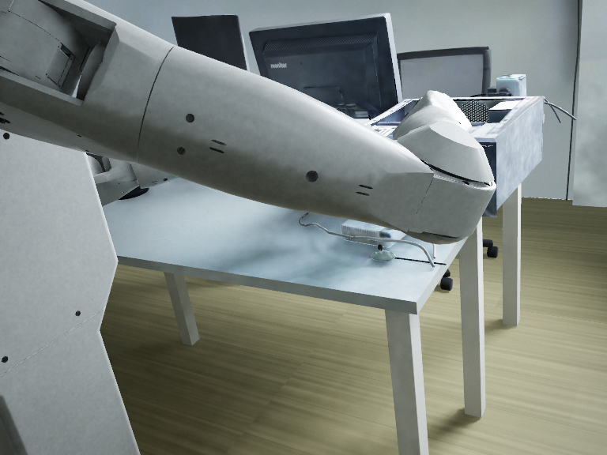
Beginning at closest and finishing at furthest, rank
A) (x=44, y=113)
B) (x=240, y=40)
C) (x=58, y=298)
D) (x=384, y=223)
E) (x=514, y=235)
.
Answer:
(x=44, y=113) → (x=384, y=223) → (x=58, y=298) → (x=240, y=40) → (x=514, y=235)

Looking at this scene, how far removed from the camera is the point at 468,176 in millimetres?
553

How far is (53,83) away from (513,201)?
1657 mm

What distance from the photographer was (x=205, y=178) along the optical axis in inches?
20.39

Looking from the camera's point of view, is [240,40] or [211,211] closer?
[211,211]

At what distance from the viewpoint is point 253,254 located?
3.884ft

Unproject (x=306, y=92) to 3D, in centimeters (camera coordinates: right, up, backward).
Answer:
(0.8, 39.2, -167.4)

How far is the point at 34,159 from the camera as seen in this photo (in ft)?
2.242

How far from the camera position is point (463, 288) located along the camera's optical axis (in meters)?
1.541

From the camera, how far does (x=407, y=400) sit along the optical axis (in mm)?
1160

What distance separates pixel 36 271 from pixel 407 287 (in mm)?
572

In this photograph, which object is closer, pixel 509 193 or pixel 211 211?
pixel 509 193

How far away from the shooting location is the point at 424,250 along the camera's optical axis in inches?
41.12

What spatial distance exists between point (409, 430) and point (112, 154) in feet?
2.997

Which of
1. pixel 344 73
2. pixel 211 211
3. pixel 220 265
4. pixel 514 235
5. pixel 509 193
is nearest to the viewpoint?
pixel 220 265

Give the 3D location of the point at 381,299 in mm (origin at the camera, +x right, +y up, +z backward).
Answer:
(130, -121, -967)

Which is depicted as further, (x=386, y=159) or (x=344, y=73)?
(x=344, y=73)

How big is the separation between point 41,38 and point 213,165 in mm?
176

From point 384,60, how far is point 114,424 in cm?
112.4

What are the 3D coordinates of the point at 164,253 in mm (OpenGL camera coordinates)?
(-301, -56, -1254)

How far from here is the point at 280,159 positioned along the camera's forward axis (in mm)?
498

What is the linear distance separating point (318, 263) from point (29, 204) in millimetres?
559

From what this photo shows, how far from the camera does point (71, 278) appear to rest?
0.743 metres
